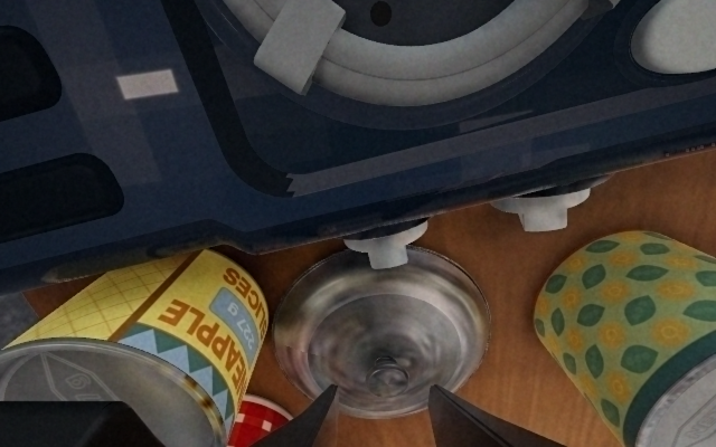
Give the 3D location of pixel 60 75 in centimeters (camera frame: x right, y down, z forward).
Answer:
(-5.6, -2.8, 6.0)

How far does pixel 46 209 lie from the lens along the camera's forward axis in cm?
6.8

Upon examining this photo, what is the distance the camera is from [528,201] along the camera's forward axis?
87 mm

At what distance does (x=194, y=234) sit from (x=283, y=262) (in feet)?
0.17

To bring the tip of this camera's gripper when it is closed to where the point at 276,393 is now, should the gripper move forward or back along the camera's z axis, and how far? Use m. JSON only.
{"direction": "forward", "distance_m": 0.033}

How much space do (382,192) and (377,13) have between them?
0.03 metres

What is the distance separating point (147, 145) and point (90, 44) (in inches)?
0.76

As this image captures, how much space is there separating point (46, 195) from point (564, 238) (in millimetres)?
158

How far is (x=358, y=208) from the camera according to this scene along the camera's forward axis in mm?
72

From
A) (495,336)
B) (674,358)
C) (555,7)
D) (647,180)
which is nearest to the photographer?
(555,7)

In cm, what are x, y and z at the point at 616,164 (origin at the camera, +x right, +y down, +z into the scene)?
(5.9, -1.3, 7.2)

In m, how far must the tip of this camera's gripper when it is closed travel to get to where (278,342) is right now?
0.05

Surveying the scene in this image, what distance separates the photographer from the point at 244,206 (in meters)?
0.07

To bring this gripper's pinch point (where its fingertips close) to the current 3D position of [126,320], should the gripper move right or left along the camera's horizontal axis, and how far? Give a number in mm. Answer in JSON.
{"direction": "left", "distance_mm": 68}

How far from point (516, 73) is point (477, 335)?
0.337 ft

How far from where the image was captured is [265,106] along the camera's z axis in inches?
2.56

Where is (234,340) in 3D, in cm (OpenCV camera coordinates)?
(-3.9, 3.7, 9.9)

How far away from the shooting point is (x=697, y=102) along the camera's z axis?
0.07 meters

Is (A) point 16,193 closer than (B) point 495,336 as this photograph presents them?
Yes

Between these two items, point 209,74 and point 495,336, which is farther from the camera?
point 495,336

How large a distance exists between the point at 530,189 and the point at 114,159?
0.09 m

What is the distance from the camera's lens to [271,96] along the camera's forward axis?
64 mm

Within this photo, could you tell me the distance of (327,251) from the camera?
0.402 feet

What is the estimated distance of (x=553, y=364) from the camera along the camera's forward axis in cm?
14.8

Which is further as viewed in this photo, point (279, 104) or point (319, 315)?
point (319, 315)

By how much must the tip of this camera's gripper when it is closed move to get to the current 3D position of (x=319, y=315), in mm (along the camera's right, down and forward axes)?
(-24, -28, 3)

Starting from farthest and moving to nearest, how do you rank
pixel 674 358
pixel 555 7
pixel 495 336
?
pixel 495 336 → pixel 674 358 → pixel 555 7
